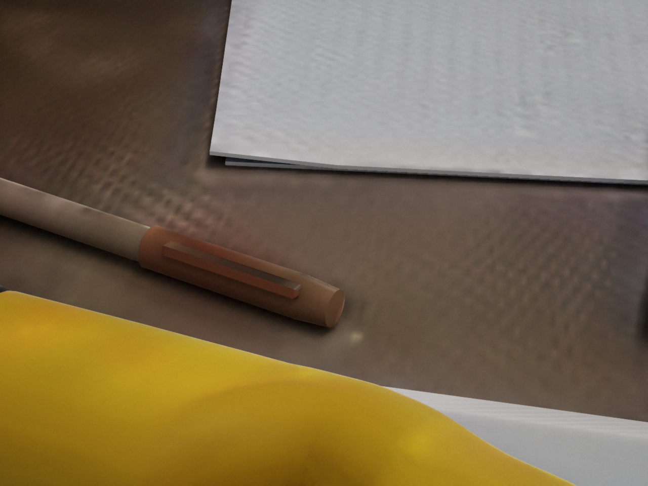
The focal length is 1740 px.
the spot at pixel <481, 410>/the spot at pixel <360, 211> closer to camera: spot at pixel <481, 410>
est. distance the spot at pixel <481, 410> to the spot at pixel <50, 266> (cm): 11
camera-nearest of the spot at pixel <540, 187> and the spot at pixel <311, 282>: spot at pixel <311, 282>
range to the spot at pixel <374, 312> (cm): 40
depth offset the spot at pixel <178, 0> relative to the spot at pixel <50, 266> (cm): 16
the pen at <33, 211> depth from viewpoint (cm): 42
